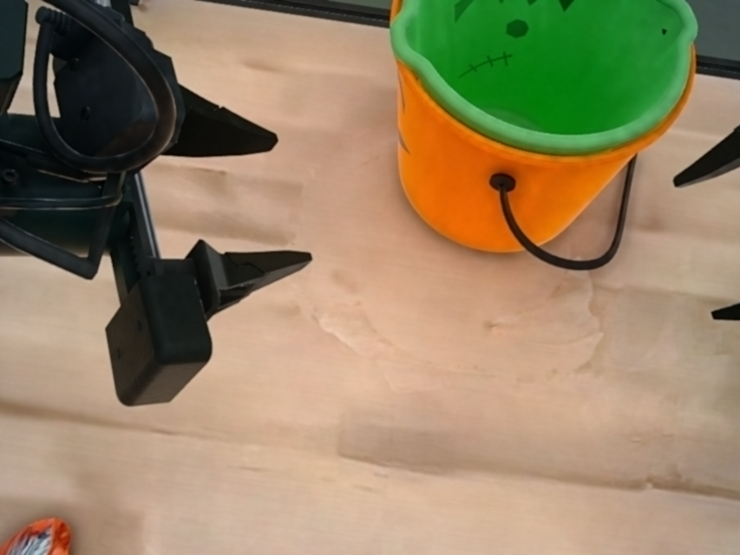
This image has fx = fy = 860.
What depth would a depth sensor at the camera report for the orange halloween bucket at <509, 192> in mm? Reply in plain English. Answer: It's about 490 mm away.
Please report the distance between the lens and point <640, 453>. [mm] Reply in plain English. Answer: 525 mm from the camera.
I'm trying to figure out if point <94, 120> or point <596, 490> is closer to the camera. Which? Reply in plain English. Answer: Point <94, 120>.
